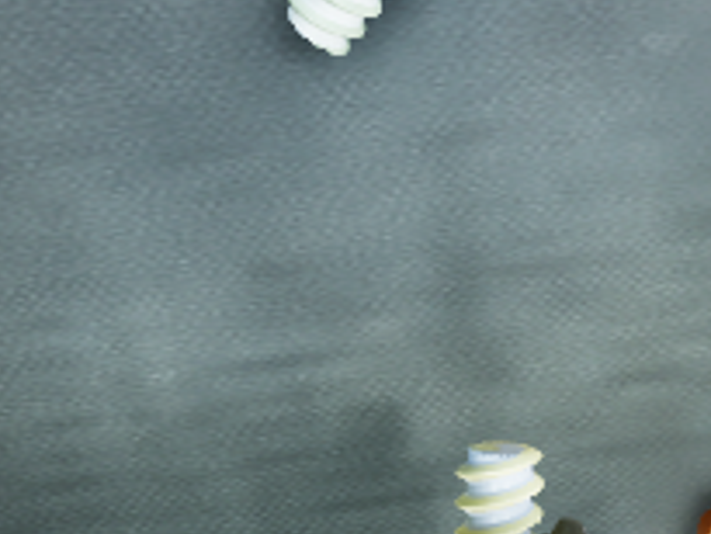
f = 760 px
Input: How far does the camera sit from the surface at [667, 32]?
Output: around 4.4 inches
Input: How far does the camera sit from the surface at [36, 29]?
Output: around 5.0 inches
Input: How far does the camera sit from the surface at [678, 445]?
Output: around 5.0 inches
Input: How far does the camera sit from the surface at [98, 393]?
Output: around 5.6 inches
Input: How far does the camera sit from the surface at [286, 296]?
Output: around 5.2 inches
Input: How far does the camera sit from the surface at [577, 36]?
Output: around 4.5 inches
